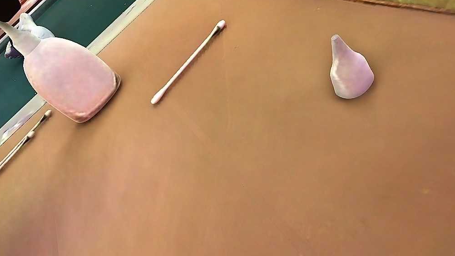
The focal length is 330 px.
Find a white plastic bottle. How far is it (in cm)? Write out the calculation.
Pixel: (51, 64)
Endpoints: (34, 49), (104, 104)
Span in the image = sqrt((104 - 34)^2 + (104 - 49)^2) = 89 px
True span ≈ 5.8 cm
Distance = focal length * true span / span in the image = 330 * 5.8 / 89 = 21.5 cm
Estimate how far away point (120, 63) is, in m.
0.276
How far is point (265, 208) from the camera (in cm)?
12.1
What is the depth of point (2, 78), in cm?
54.3
